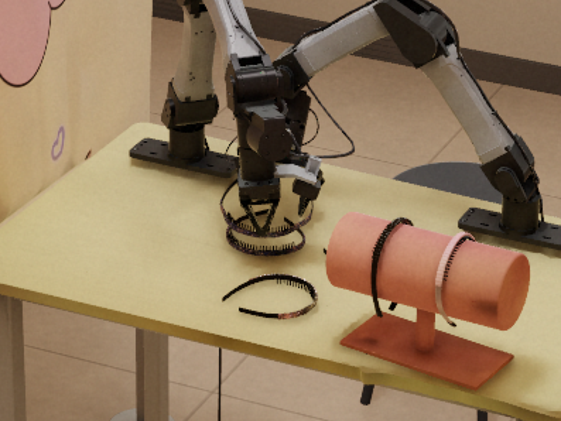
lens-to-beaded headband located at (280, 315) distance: 12.4 feet.
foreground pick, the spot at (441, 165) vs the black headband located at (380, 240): The black headband located at (380, 240).
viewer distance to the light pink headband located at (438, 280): 11.7 feet.
